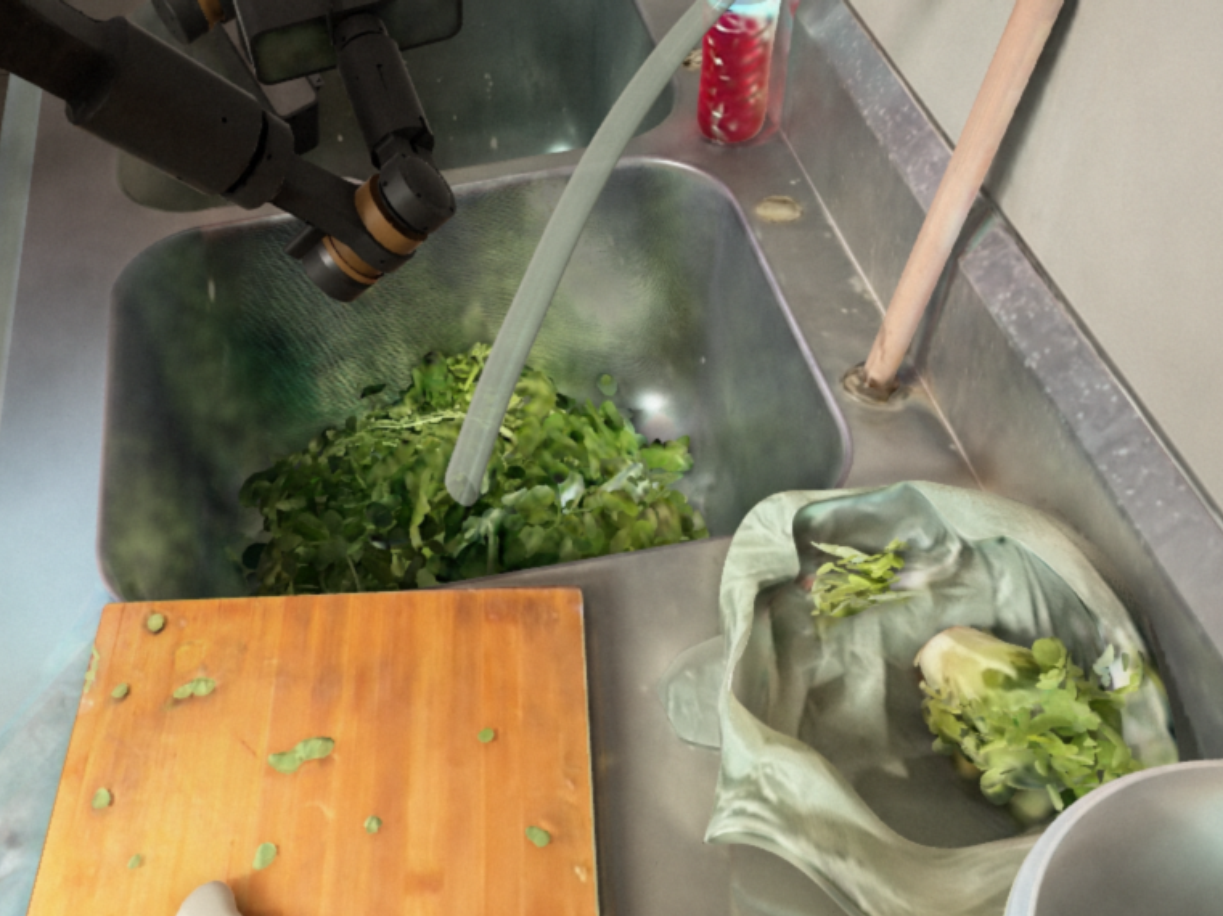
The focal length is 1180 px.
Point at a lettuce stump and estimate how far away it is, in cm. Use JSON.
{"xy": [1016, 725], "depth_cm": 57.8}
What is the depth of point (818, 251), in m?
0.902
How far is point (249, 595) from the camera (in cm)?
108.4
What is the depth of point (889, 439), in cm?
78.1
